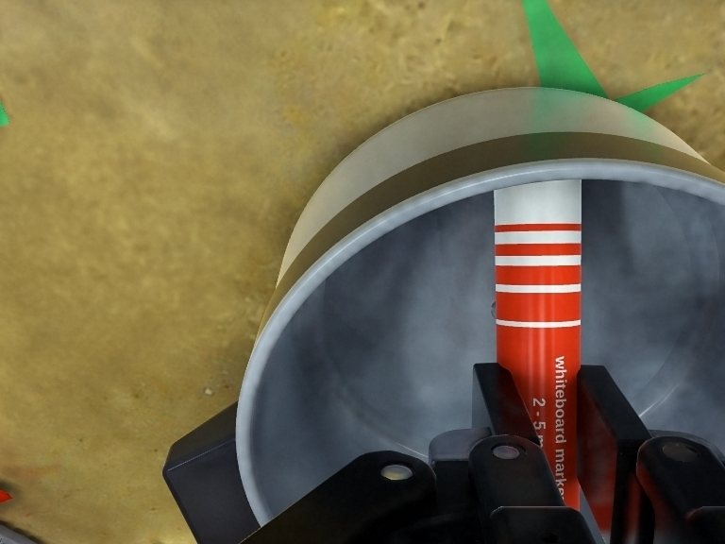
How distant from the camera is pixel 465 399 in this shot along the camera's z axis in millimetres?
216

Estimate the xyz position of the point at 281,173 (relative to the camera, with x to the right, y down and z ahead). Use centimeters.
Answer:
(-2.0, -2.4, 18.9)

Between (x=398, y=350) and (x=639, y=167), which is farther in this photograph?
(x=398, y=350)

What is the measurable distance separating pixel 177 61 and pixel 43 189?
49 mm

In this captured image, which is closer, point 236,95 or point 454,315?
point 236,95

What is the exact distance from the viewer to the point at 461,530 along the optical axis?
0.380ft

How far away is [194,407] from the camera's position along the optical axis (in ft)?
0.737

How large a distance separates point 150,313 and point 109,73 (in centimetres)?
6.6

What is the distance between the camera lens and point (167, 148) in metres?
0.186

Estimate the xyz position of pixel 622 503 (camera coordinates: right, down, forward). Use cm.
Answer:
(4.5, 4.0, 13.1)

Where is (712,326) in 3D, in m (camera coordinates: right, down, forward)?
(0.092, 0.014, 0.201)

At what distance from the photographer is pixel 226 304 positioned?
0.207 metres

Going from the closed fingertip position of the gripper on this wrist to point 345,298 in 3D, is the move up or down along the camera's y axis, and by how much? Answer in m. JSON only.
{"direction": "up", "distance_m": 0.022}

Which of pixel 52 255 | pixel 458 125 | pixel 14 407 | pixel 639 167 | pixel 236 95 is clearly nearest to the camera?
pixel 639 167

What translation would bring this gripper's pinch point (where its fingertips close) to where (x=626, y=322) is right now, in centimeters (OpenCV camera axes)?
(3.2, -1.6, 3.6)

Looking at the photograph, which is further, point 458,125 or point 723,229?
point 723,229

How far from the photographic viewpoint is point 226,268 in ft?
0.663

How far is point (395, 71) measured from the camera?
0.176 metres

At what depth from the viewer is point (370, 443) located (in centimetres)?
21.9

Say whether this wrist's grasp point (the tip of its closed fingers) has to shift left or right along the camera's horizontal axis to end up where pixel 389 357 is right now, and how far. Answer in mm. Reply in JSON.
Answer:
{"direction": "left", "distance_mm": 31}

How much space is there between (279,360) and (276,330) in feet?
0.154

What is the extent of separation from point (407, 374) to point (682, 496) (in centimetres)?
11.0

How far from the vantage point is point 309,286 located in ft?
0.439

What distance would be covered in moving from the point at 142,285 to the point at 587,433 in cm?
12.1

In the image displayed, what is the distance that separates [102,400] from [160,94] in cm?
9.6

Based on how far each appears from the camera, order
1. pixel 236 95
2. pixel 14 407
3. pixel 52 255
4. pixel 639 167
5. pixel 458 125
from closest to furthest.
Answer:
pixel 639 167 → pixel 458 125 → pixel 236 95 → pixel 52 255 → pixel 14 407

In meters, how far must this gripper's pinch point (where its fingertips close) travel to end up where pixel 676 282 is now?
0.059
